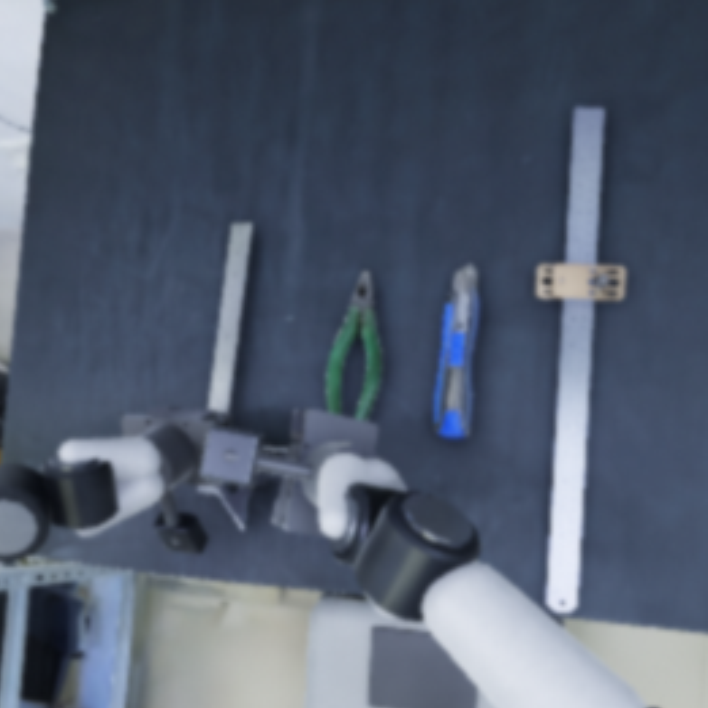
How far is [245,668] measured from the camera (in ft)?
4.972

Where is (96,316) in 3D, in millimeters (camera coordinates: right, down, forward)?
(-309, -35, 851)

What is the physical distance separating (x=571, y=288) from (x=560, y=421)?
124 millimetres

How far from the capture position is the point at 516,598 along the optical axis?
0.380 meters

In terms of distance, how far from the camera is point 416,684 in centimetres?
121.1

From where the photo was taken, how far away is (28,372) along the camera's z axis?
0.861m

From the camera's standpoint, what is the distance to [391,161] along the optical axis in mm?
785

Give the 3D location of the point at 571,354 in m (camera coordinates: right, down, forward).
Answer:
(0.201, 0.009, 0.674)

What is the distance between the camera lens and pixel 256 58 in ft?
2.834

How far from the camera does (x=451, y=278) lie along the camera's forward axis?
73.7cm

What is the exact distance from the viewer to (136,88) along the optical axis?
905mm
